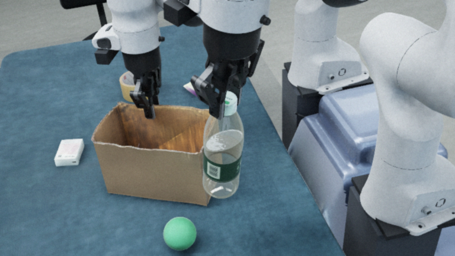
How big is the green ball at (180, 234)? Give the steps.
True span ≈ 6.3 cm
Endpoints: (180, 216), (180, 250)
Span in pixels = 250 − 216 = 34 px
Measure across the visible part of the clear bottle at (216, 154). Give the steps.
True span ≈ 6.2 cm
Endpoints: (203, 154), (241, 154)
Span in pixels = 241 − 203 = 38 px
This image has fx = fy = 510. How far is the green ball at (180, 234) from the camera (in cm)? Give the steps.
Depth = focal length × true span ÷ span in pixels = 510 × 6.3 ÷ 34 = 94.5 cm
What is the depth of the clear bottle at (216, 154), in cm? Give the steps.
Depth = focal length × true span ÷ span in pixels = 510 × 6.2 ÷ 38 = 83.2 cm
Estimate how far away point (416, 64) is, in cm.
80.1
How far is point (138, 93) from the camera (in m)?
1.015
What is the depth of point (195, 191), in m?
1.059
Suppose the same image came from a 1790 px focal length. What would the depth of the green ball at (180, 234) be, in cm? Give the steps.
Depth = focal length × true span ÷ span in pixels = 1790 × 6.3 ÷ 34 = 331.7 cm
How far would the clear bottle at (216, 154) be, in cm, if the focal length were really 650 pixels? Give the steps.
Depth = focal length × true span ÷ span in pixels = 650 × 6.2 ÷ 38 = 106.1 cm
